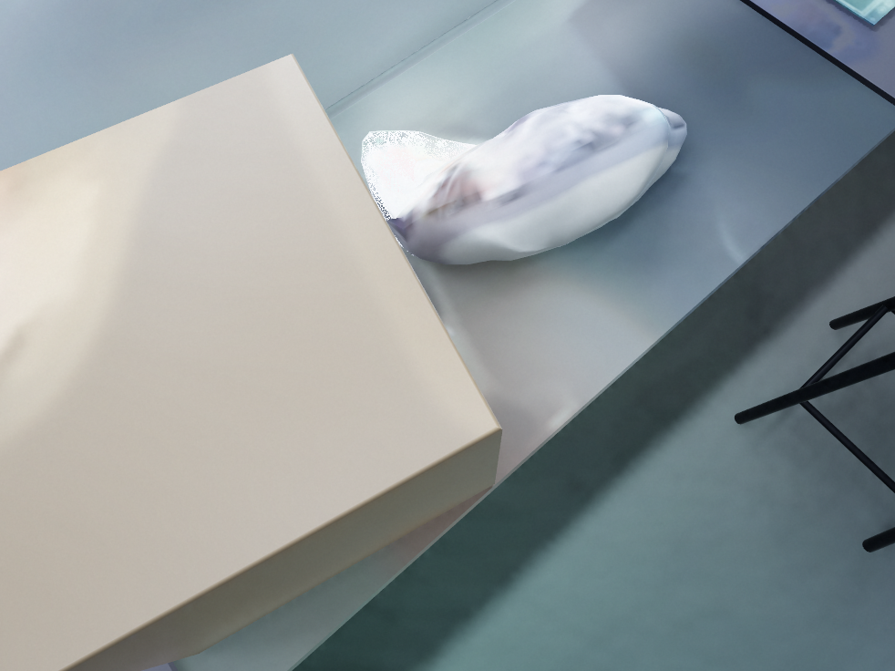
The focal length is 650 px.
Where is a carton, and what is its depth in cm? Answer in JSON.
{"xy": [170, 359], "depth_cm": 25.6}
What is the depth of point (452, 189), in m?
0.43
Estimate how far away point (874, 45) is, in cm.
53.3
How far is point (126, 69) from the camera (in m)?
0.55
